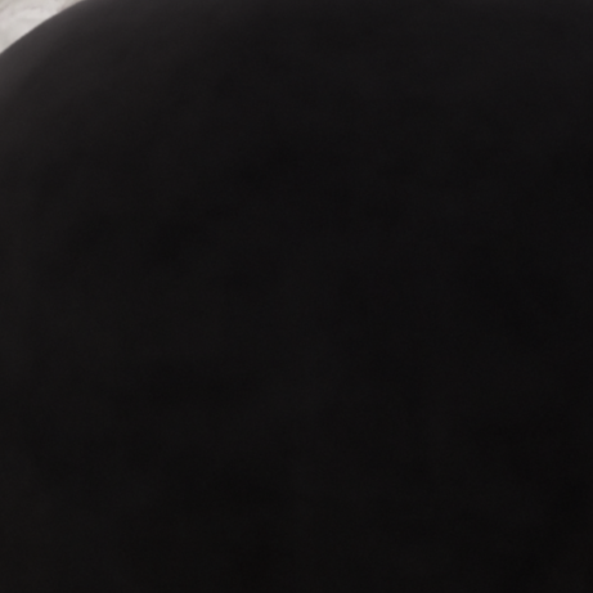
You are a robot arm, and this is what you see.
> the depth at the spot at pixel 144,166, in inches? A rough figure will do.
about 1 in
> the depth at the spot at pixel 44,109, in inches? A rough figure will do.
about 1 in
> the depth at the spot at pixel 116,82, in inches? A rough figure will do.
about 1 in
